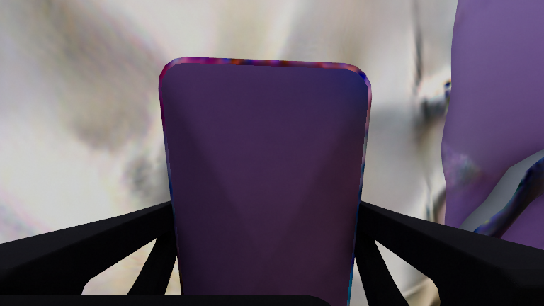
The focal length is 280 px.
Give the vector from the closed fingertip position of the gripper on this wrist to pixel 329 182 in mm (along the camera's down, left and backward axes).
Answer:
(-15, -23, 18)

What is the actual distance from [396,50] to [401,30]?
13mm

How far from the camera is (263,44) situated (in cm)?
16.3

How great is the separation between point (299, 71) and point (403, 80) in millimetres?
127

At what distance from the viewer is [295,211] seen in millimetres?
107

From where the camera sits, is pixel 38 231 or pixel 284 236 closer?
pixel 284 236

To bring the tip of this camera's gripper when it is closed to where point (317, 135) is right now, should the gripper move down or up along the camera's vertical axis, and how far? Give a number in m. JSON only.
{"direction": "up", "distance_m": 0.032}

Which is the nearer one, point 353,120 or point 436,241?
point 436,241

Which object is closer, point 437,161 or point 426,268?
point 426,268

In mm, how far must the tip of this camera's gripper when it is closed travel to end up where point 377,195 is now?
118

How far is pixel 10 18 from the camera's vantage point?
14.9 centimetres

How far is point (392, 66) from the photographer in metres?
0.187

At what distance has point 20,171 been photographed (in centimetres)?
16.7

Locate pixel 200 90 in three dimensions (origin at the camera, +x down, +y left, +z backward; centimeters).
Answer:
(-2.1, 2.4, -9.4)

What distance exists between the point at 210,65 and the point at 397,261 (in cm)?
20.2

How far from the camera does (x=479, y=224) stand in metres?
0.221

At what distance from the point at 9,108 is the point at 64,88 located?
0.114 ft

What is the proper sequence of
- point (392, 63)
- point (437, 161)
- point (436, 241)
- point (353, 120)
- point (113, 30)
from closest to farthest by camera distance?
point (436, 241) → point (353, 120) → point (113, 30) → point (392, 63) → point (437, 161)

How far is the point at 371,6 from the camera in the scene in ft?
0.581

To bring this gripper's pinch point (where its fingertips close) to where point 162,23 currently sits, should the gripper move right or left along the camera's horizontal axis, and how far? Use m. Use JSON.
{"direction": "left", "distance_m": 0.056}

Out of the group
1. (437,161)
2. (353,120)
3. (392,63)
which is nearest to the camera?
(353,120)

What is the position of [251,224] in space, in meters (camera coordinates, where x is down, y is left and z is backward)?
(0.027, 0.008, -0.109)

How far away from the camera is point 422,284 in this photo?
0.220 meters

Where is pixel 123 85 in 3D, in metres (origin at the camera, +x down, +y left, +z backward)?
(-0.038, 0.083, -0.159)

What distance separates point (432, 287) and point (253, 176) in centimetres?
20.6

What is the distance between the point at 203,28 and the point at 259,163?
0.096 m

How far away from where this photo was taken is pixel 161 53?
0.154 m
